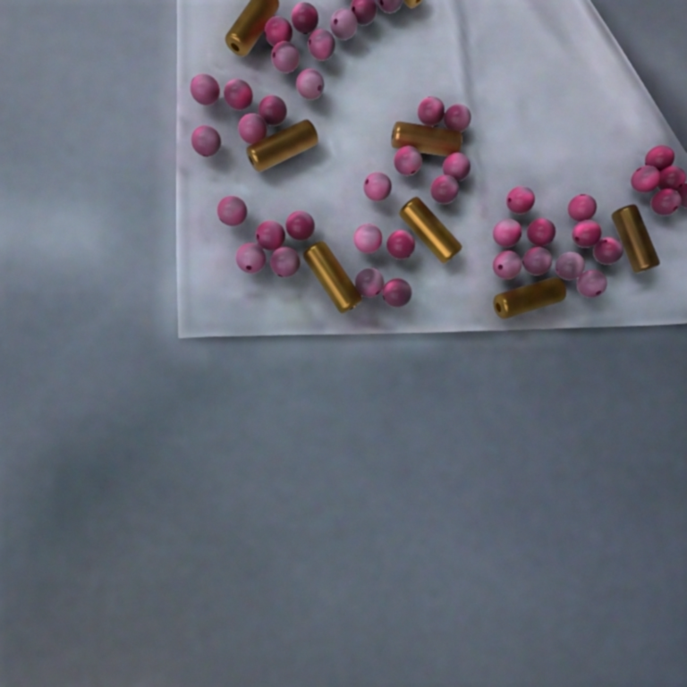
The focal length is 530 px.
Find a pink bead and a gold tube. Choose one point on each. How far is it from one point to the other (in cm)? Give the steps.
Pink bead: pixel (654, 158), depth ~ 16.0 cm
Gold tube: pixel (425, 219), depth ~ 14.5 cm
Difference in the image plane ~ 7.4 cm
Depth difference = 16.0 - 14.5 = 1.5 cm
Distance = sqrt(difference in the image plane**2 + depth difference**2) = sqrt(7.4**2 + 1.5**2) = 7.6 cm
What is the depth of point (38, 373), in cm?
13.4
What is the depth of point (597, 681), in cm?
14.1
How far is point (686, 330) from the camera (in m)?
0.162
